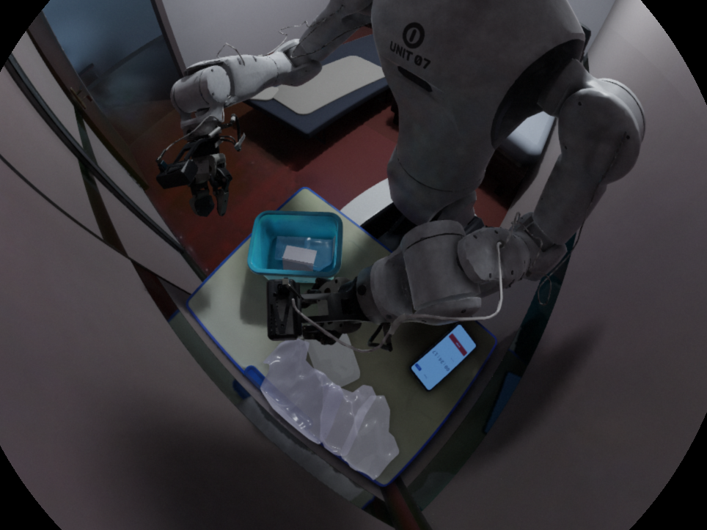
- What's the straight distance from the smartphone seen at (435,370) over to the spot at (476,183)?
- around 0.432 metres
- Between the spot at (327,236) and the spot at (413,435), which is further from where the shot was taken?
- the spot at (327,236)
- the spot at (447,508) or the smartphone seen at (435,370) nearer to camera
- the spot at (447,508)
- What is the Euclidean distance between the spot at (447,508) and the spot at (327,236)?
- around 0.614 metres
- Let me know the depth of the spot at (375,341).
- around 0.581 metres
